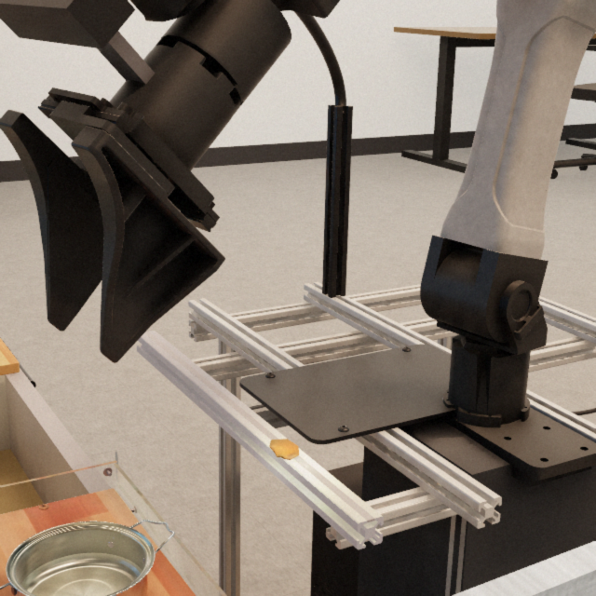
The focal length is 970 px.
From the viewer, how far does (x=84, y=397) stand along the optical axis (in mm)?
2282

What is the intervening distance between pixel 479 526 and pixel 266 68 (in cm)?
33.2

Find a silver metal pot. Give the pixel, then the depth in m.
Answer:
(118, 561), 0.703 m

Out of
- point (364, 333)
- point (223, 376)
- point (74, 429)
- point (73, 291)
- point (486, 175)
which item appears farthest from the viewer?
point (74, 429)

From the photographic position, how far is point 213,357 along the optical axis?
0.947 meters

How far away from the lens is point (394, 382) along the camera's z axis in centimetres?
82.9

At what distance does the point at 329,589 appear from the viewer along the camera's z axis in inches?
40.39

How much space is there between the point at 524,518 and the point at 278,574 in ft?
3.066

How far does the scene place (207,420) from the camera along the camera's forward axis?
2.174 metres

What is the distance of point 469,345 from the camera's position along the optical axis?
2.496 ft

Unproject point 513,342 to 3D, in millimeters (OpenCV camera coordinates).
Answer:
(162, 33, 728)

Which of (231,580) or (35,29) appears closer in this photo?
(35,29)

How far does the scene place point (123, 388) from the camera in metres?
2.334

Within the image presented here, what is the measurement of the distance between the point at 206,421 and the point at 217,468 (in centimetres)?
22.7

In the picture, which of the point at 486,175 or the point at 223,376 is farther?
the point at 223,376

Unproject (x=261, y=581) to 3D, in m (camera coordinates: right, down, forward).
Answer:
(-0.060, 0.465, 1.590)

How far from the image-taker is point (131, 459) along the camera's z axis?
78.25 inches

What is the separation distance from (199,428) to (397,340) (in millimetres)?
1227
